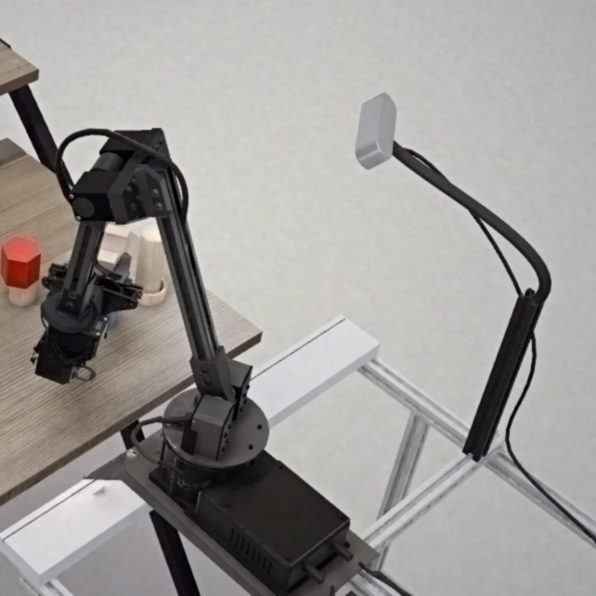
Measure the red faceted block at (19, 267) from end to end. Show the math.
Physical span ≈ 5.4 cm
Endpoints: (19, 287), (21, 237)
Apparent span = √((21 - 19)² + (287 - 237)²) = 50 px
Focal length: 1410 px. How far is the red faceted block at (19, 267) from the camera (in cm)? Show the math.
Distance from the camera = focal length · physical span / apparent span = 1410 · 5.4 / 50 = 152.3 cm
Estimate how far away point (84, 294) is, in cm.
129.7
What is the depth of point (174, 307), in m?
1.60
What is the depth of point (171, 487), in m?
1.36
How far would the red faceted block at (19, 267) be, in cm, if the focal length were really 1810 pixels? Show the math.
Distance from the camera = focal length · physical span / apparent span = 1810 · 5.4 / 50 = 195.5 cm
